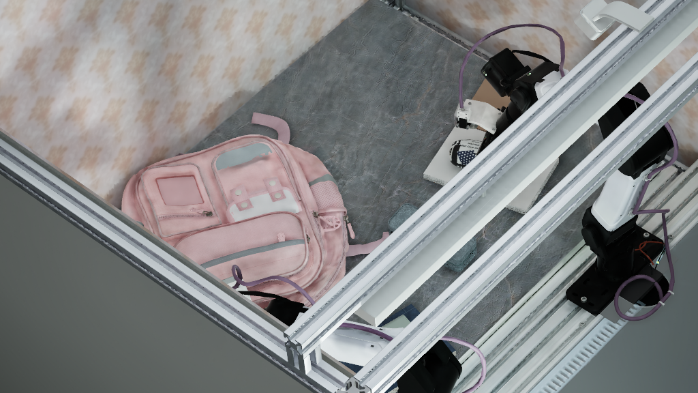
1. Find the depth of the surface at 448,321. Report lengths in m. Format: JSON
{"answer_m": 2.81}
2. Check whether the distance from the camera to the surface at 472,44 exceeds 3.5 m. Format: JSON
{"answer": true}
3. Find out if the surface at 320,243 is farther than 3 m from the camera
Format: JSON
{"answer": true}
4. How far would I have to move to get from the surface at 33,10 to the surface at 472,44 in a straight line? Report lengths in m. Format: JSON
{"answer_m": 1.04}
